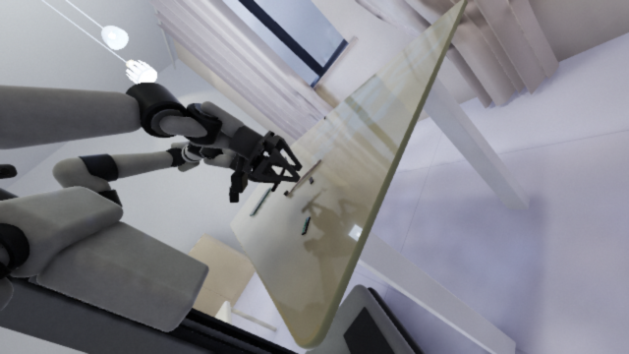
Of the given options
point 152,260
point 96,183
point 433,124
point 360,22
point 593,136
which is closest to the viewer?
point 152,260

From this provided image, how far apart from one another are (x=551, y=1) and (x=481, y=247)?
1.168 meters

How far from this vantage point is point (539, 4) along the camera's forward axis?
898 millimetres

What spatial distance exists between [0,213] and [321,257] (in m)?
0.569

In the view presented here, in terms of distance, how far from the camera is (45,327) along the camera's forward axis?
0.410 m

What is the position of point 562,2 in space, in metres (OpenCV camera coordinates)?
(1.121, -0.788, 0.862)

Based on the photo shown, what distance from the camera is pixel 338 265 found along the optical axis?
23.2 centimetres

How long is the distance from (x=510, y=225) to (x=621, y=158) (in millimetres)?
368

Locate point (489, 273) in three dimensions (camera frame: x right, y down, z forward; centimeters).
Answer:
(64.9, 35.8, 70.6)

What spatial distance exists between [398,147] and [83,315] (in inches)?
29.31

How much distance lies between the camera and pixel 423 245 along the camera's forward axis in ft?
3.201

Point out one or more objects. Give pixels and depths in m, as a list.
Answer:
- dining chair (226, 317): 1.181 m

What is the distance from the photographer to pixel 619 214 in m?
0.562

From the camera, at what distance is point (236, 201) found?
0.509m

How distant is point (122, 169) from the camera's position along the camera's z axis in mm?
602

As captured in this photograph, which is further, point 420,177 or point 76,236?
point 420,177

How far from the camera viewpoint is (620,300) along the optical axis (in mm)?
481

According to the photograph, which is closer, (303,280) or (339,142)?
(303,280)
